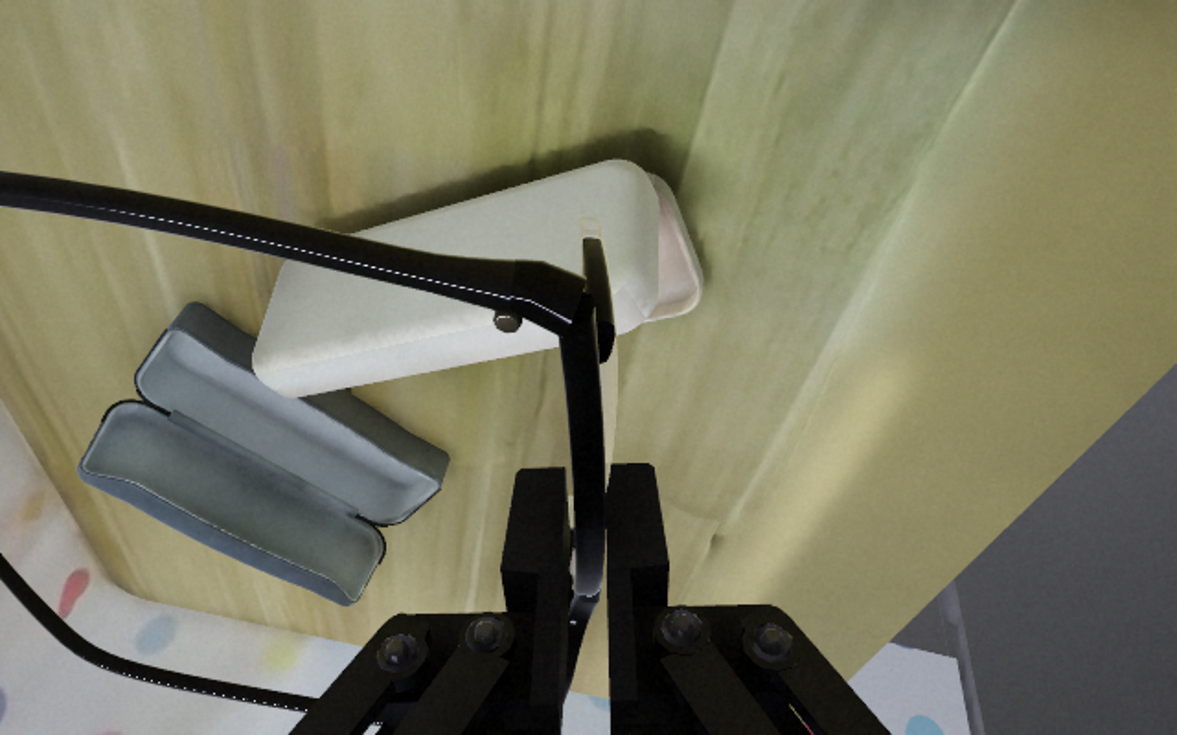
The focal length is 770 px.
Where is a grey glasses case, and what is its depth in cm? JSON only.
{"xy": [319, 502], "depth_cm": 43.5}
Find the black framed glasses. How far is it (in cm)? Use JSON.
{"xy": [554, 300], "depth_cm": 7.6}
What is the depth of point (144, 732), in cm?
58.5
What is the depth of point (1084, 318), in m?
0.310
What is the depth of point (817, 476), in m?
0.408
